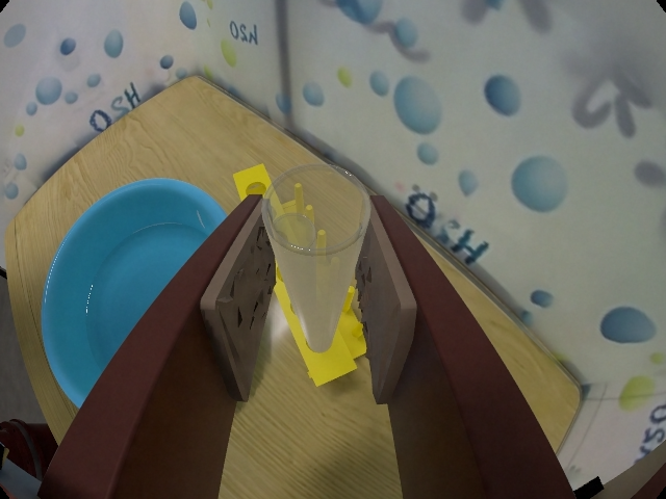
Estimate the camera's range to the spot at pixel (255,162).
Depth: 396 mm.
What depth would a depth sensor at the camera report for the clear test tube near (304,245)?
Estimated at 82 mm.
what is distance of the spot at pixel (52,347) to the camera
182 mm from the camera.
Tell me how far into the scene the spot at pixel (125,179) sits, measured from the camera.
The depth is 378 mm.
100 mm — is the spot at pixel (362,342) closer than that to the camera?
no
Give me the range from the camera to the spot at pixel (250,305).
Depth: 46 mm.
